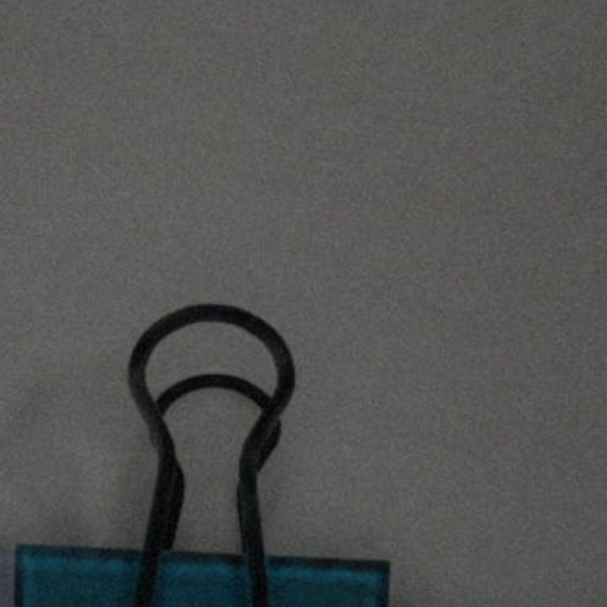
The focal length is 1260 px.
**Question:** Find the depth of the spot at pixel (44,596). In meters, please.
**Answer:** approx. 0.138 m

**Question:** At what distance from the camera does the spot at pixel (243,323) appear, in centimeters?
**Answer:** approx. 13.3 cm

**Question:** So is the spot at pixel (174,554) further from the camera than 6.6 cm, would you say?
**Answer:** yep

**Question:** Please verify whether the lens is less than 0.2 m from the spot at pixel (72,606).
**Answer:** yep

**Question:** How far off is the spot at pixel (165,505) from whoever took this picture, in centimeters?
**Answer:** approx. 13.5 cm

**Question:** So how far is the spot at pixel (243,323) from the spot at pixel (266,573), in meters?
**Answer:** approx. 0.028 m

